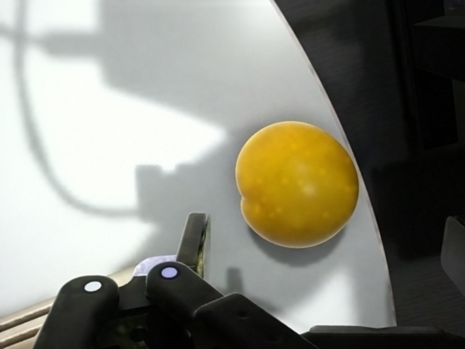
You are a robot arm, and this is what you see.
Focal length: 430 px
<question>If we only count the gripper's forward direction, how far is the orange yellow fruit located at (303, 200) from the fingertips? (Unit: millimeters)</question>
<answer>The orange yellow fruit located at (303, 200) is 18 millimeters ahead.</answer>
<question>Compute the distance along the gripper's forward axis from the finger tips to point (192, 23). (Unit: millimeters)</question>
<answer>That'd be 72 millimeters.</answer>
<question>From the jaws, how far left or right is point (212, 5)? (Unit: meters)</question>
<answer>It comes to 0.046 meters to the left.</answer>
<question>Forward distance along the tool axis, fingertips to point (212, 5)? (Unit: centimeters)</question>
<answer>7.2 centimeters forward.</answer>
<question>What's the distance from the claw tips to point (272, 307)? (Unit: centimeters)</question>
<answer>The gap is 11.9 centimeters.</answer>
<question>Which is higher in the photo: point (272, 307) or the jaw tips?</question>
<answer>In the photo, the jaw tips appear higher than point (272, 307).</answer>
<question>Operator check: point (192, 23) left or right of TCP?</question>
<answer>Left, no doubt.</answer>
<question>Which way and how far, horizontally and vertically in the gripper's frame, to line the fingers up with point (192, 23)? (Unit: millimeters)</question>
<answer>The in-plane displacement from the gripper axis to point (192, 23) amounts to 56 millimeters to the left and 72 millimeters up.</answer>
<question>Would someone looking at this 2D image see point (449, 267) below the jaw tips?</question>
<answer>Yes.</answer>
